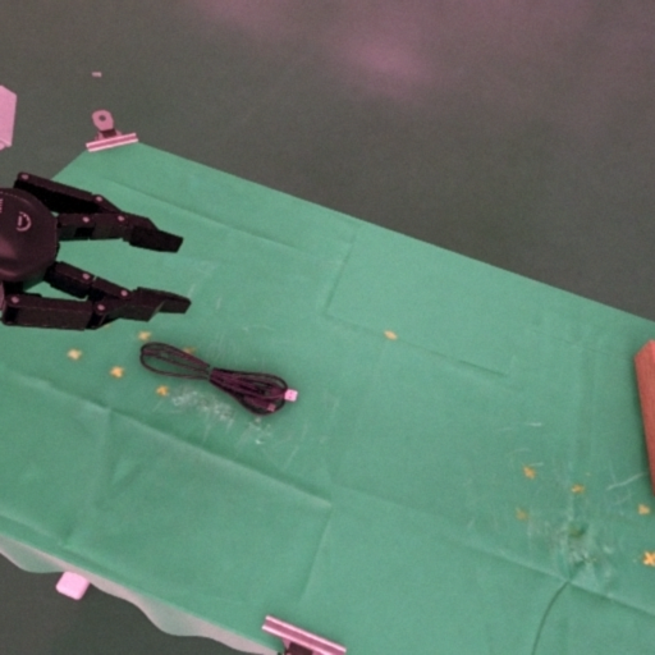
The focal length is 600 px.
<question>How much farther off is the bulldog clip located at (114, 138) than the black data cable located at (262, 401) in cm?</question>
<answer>~26.6 cm</answer>
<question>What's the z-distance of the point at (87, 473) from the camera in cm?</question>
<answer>~60.6 cm</answer>
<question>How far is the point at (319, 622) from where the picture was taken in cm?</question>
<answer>~55.1 cm</answer>
